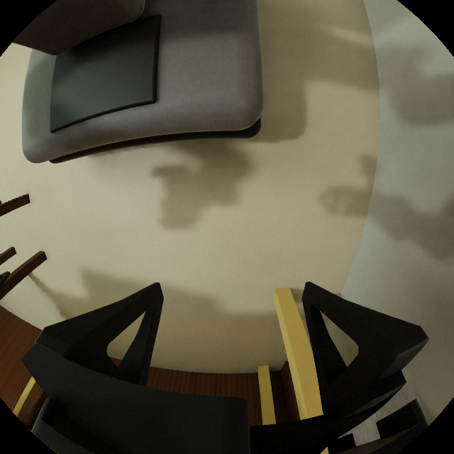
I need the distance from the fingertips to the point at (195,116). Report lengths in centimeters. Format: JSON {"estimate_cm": 20.8}
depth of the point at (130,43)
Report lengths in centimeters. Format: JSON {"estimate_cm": 15.5}
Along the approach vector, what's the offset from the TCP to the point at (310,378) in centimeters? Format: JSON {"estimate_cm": 5.5}
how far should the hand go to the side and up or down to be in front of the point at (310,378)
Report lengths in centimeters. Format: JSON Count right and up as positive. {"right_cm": 15.8, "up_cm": -29.8}
